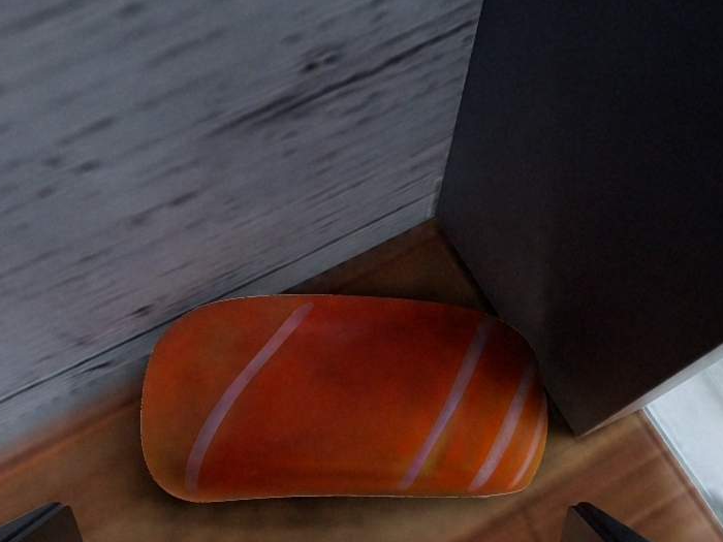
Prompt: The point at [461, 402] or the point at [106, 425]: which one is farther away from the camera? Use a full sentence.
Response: Of the pair the point at [461, 402] and the point at [106, 425], the one farther out is the point at [106, 425].

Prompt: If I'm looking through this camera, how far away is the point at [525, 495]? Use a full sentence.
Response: The picture puts the point at [525, 495] at a depth of 153 mm.

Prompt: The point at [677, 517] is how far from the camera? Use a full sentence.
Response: Along the camera's viewing axis, the point at [677, 517] is 152 mm out.

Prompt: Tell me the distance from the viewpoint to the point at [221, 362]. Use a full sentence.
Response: By my estimate, the point at [221, 362] is 134 mm from the camera.

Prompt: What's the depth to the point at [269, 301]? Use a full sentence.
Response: The point at [269, 301] lies at roughly 137 mm from the camera.

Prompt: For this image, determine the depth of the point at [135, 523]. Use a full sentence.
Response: The picture puts the point at [135, 523] at a depth of 151 mm.

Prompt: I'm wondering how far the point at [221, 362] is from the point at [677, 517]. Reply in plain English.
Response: Straight-line distance, the point at [677, 517] to the point at [221, 362]: 79 mm.

